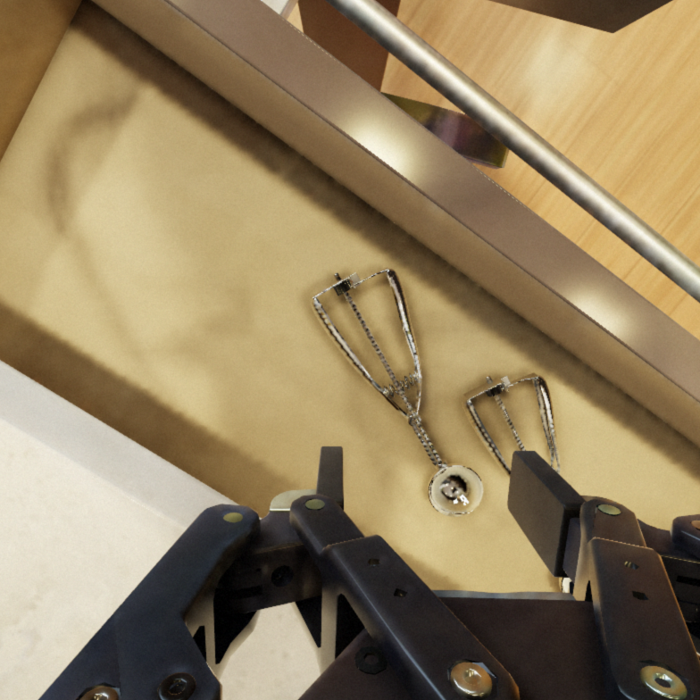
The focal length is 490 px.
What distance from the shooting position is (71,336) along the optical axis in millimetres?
364

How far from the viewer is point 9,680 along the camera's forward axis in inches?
8.20

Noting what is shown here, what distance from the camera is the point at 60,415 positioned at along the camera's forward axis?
211 mm

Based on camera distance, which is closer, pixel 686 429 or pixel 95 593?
pixel 95 593

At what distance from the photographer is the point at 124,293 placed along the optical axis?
1.181 ft

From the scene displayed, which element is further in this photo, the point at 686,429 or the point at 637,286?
the point at 637,286

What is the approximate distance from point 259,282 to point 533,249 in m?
0.20

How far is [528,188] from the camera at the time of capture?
41.32 inches

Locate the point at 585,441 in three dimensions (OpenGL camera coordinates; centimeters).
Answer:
(18.9, -7.4, -39.4)

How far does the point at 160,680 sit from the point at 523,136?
25.5 centimetres

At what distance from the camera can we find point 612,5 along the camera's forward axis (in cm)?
41.4

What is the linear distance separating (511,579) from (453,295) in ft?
0.83

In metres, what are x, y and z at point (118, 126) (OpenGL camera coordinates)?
(-0.161, 0.154, -0.339)

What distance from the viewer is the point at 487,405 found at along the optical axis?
38.6cm

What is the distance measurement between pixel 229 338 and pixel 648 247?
27.3 cm

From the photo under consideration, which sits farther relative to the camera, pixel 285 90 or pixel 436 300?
pixel 436 300

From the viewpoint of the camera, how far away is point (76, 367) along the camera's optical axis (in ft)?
1.21

